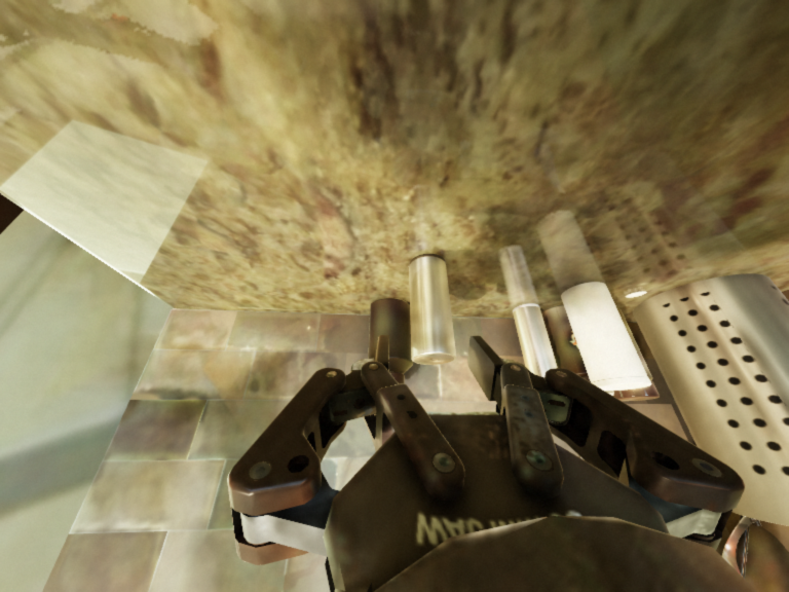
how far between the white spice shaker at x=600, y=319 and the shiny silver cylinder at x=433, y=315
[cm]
I get 15.9cm.
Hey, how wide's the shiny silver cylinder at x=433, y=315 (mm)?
29mm, roughly.
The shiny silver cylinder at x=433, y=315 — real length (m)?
Estimated 0.083m.
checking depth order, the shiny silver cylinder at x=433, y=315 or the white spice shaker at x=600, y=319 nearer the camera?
The shiny silver cylinder is nearer the lens.
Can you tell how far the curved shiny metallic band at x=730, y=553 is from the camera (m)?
The curved shiny metallic band at x=730, y=553 sits about 0.199m away.
